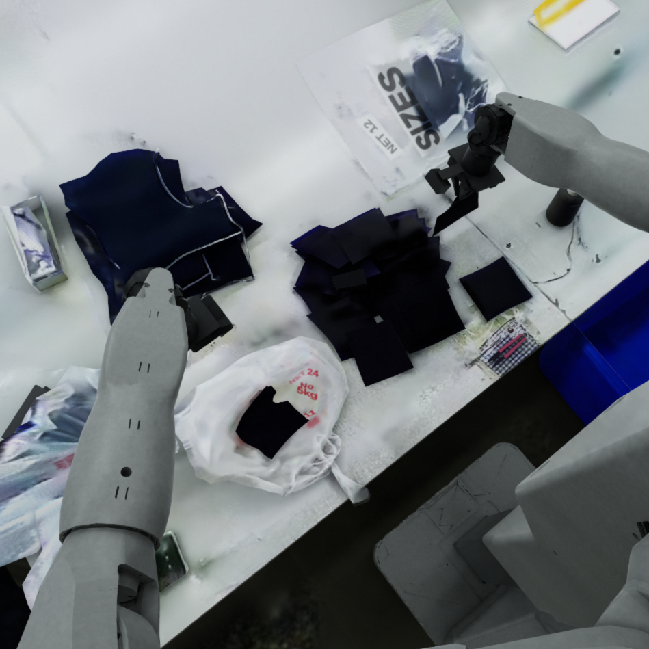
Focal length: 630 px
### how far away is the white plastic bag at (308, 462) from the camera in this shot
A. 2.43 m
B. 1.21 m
B

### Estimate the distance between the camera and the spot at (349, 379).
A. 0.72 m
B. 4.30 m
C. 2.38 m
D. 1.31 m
D

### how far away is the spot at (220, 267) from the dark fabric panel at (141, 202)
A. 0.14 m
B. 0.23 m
B

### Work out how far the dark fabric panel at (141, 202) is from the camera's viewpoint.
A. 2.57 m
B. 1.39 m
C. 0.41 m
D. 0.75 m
B

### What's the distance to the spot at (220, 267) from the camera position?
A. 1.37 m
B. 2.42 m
A

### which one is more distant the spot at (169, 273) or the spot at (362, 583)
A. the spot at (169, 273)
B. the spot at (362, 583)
B

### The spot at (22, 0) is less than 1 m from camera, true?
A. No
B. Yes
A

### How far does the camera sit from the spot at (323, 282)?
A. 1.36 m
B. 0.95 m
A

